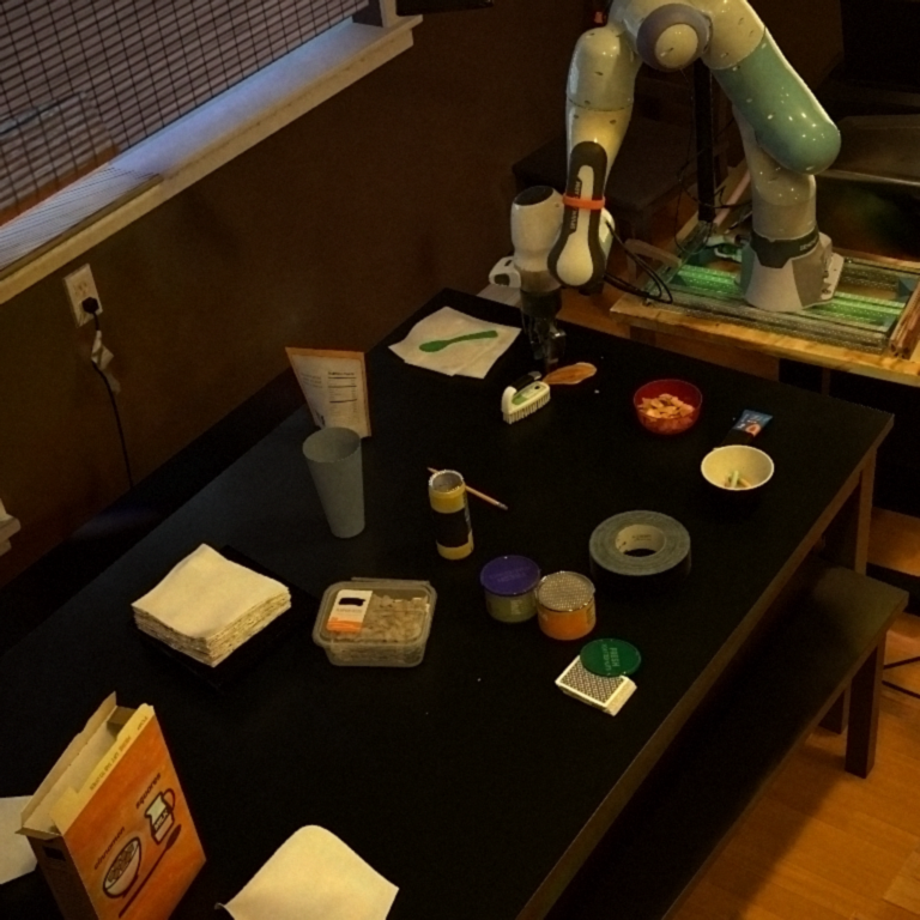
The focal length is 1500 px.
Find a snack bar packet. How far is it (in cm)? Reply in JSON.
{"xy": [744, 428], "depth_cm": 256.7}
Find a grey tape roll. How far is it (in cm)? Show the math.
Position in the image: (676, 569)
Edges: (589, 554), (689, 554)
Size in the image = 689 - 589 = 100 px
Actual size ≈ 15.2 cm
Distance from the camera = focal length × actual size / size in the image = 1500 × 15.2 / 100 = 228.0 cm
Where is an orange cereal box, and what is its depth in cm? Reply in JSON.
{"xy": [137, 830], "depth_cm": 180.9}
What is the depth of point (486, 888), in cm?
189.7
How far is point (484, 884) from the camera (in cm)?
190.2
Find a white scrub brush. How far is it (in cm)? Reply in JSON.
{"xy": [519, 406], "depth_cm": 266.3}
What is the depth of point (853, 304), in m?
2.71
